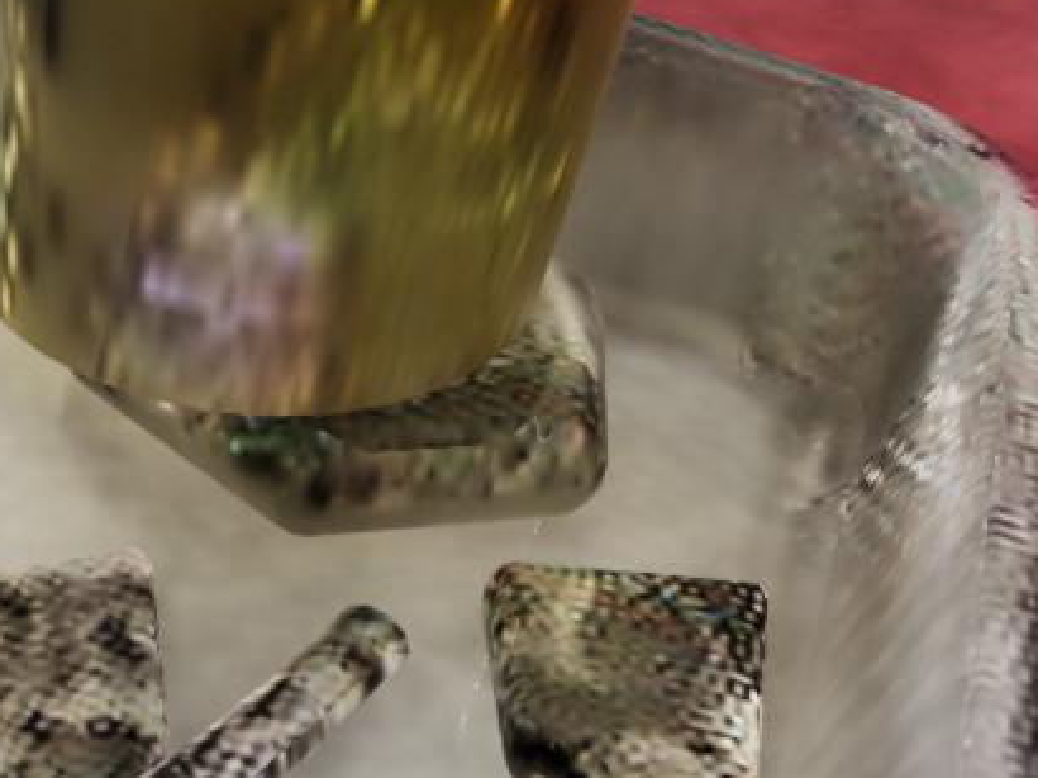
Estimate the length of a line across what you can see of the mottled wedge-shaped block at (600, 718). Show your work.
True size ≈ 3.2 cm
Edge pixels: (496, 711), (758, 729)
Apparent size = √((758 - 496)² + (729 - 711)²) = 263 px
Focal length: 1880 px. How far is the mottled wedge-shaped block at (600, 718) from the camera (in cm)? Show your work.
Depth = focal length × true size / apparent size = 1880 × 3.2 / 263 = 22.9 cm
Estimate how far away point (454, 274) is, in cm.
22.6
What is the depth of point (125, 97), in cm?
20.3
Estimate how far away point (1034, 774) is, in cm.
19.4
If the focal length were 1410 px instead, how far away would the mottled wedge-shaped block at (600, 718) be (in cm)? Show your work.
Depth = focal length × true size / apparent size = 1410 × 3.2 / 263 = 17.2 cm
